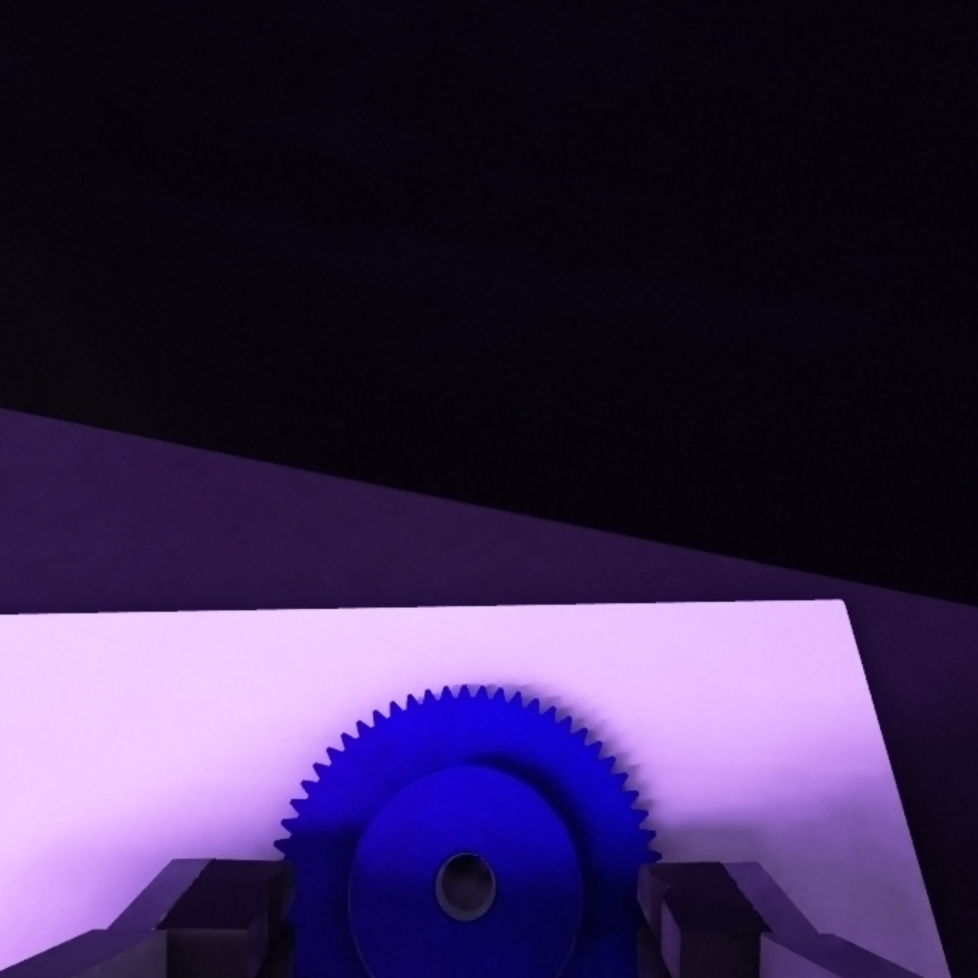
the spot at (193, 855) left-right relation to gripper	Left
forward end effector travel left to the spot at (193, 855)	2.5 cm
